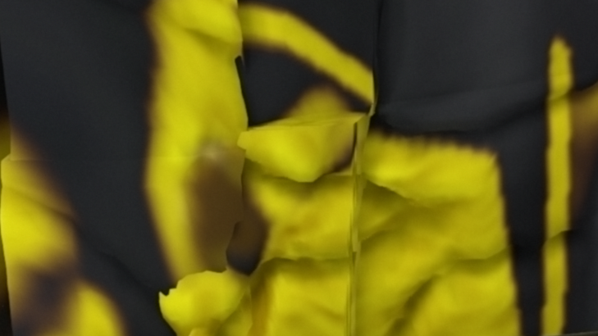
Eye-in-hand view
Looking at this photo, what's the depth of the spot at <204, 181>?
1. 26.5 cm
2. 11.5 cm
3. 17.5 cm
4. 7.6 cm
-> 4
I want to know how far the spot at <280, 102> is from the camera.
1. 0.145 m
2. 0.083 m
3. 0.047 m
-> 2
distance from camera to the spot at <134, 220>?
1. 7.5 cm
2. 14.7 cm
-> 1
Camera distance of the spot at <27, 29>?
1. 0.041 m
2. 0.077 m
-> 2
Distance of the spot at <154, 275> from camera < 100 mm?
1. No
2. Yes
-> 2
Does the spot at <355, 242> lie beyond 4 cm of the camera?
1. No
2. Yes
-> 2
